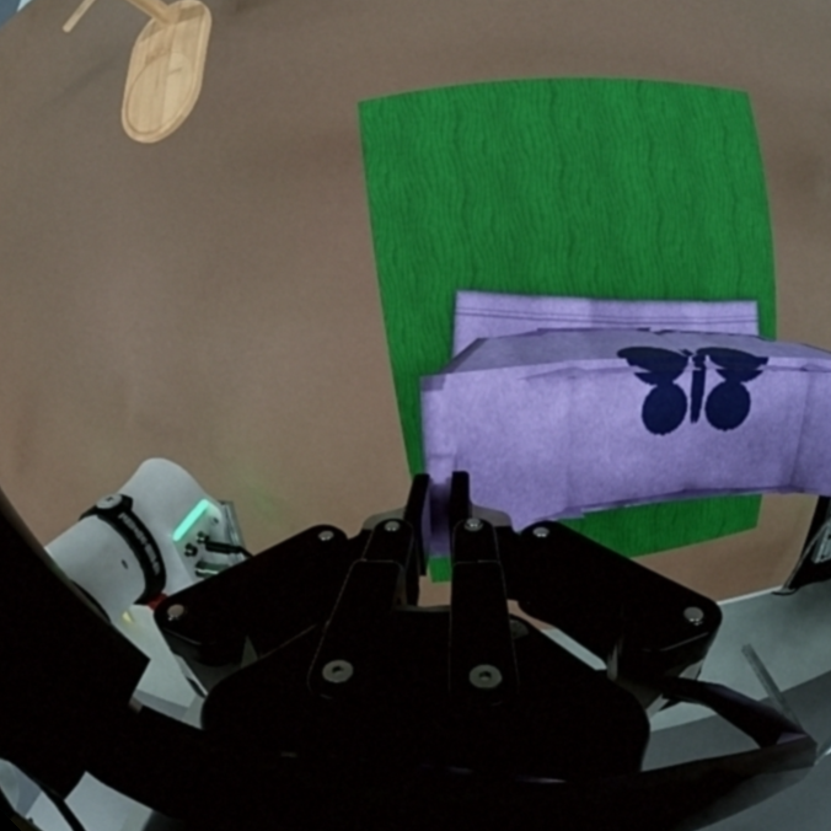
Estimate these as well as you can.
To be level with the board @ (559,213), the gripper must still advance 195 mm.
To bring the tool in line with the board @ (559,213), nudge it right.
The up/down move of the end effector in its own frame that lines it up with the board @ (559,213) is 139 mm up.
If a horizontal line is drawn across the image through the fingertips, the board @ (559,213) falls above it.
